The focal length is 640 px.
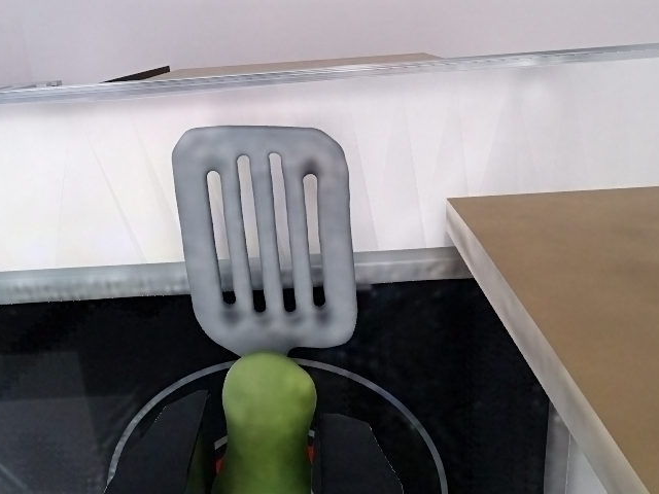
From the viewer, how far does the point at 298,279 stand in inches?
5.00

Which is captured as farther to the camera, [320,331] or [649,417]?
[320,331]

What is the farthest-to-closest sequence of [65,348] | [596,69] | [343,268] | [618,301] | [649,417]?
[65,348] → [596,69] → [343,268] → [618,301] → [649,417]

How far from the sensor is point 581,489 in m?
0.20

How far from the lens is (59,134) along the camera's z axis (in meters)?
0.17

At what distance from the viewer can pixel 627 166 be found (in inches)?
6.74

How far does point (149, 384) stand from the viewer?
18.7cm

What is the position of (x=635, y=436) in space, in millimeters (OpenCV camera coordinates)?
(35, 22, 74)

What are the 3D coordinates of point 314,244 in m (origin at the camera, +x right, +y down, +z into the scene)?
(-0.004, -0.001, 0.178)

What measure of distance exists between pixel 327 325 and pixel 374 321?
0.175 feet

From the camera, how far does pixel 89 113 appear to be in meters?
0.17

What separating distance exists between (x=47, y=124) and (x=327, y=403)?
0.11 metres

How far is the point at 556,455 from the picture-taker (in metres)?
0.20

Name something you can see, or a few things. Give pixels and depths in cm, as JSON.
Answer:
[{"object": "spatula", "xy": [258, 407], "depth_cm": 12.3}]

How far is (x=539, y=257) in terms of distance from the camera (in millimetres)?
127

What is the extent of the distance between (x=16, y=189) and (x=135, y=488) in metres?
0.10

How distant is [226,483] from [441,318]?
0.08m

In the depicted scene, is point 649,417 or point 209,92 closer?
point 649,417
